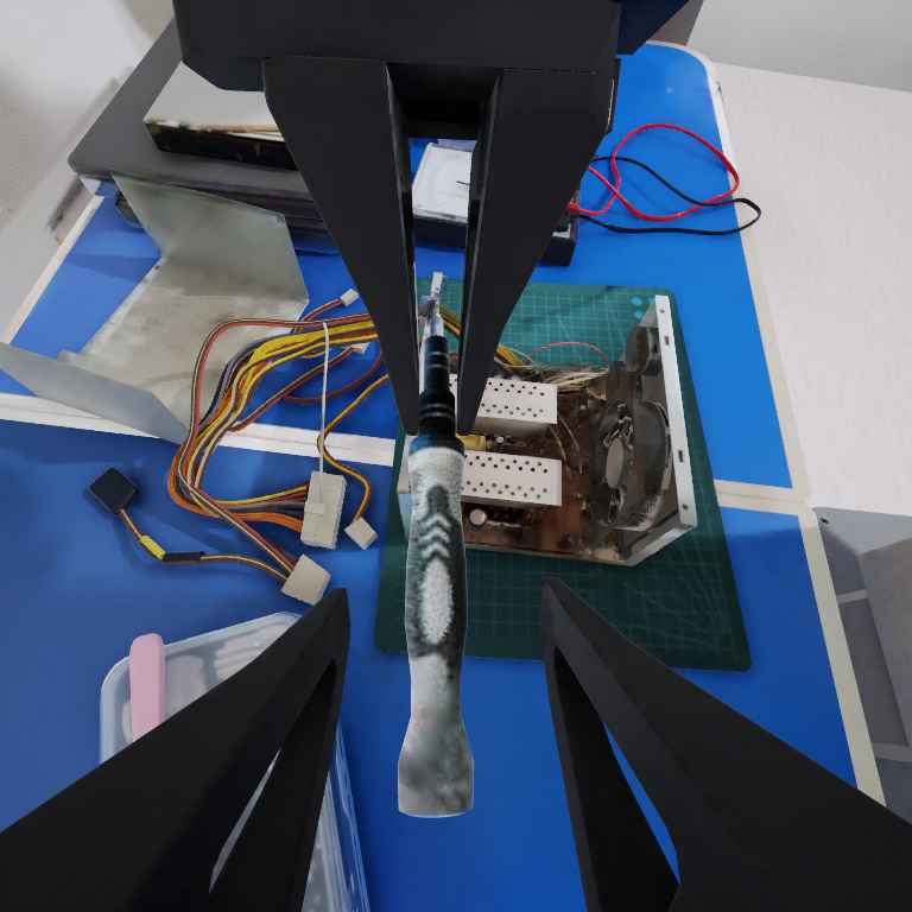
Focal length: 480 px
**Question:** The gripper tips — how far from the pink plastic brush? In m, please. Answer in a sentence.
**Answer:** The separation between the fingertips and the pink plastic brush measures 0.170 metres.

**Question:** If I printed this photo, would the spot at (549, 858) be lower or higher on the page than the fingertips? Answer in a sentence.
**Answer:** In the photo, the spot at (549, 858) appears lower than the fingertips.

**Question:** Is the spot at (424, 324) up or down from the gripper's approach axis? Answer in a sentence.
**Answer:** In the gripper frame, the vertical direction toward the spot at (424, 324) is up.

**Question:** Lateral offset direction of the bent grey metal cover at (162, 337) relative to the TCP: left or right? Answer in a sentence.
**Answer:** In this image, the bent grey metal cover sits on the gripper's left.

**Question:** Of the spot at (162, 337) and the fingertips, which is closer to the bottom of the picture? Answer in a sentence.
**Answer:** The fingertips are nearer the bottom of the picture than the spot at (162, 337).

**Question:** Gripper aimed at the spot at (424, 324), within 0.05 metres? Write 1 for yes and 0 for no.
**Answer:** 1

